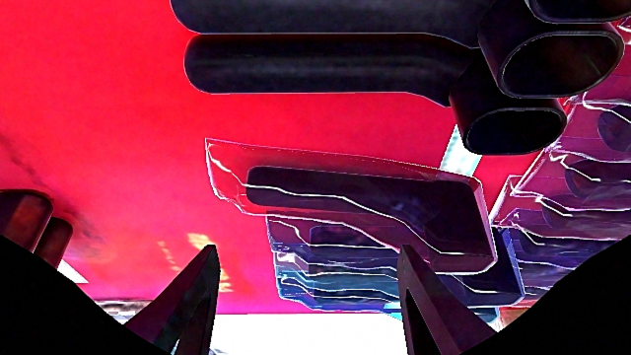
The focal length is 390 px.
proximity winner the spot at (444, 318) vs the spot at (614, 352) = spot at (614, 352)
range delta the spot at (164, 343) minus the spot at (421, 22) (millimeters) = -39
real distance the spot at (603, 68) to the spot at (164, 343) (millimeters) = 141
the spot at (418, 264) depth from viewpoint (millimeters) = 122
